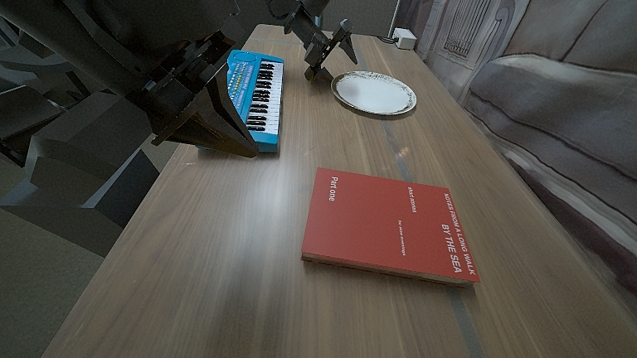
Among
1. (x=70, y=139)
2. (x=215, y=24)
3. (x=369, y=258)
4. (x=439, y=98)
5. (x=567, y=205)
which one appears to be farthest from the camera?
(x=439, y=98)

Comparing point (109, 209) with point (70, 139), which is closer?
point (70, 139)

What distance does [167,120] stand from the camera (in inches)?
5.39

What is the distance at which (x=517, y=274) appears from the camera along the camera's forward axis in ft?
1.032

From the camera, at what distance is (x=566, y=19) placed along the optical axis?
1.229ft

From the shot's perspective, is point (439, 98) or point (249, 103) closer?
point (249, 103)

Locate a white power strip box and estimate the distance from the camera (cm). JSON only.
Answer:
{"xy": [402, 41], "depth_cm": 91.8}

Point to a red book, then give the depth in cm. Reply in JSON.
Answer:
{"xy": [411, 223], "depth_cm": 31.5}

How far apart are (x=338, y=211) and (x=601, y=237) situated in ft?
1.468

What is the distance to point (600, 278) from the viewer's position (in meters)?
0.322

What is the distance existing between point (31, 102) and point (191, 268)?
11.53 inches

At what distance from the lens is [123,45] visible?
108mm

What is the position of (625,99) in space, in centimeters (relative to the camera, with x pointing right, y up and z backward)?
(48.5, 12.6, -32.3)

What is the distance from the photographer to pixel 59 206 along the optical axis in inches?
12.60

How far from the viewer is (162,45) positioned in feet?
0.361

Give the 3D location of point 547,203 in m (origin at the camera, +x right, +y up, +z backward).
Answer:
(0.468, -0.050, -0.418)

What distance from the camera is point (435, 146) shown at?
1.646 feet

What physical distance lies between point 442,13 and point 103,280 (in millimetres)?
1144

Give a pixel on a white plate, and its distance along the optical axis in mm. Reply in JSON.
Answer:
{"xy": [362, 90], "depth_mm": 647}

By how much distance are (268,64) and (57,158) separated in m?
0.643
